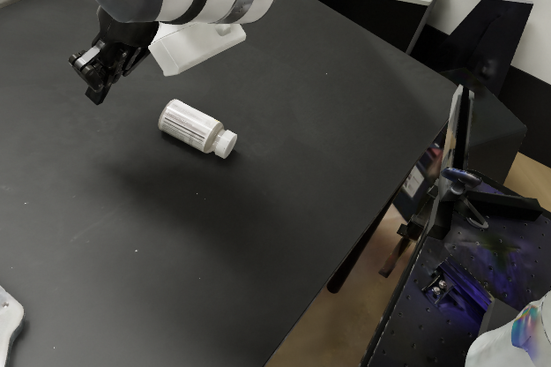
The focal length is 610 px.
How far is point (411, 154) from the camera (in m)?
1.02
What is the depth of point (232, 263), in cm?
77.7
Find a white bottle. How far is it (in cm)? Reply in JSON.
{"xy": [200, 138], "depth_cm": 86.2}
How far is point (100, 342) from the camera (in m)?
0.66
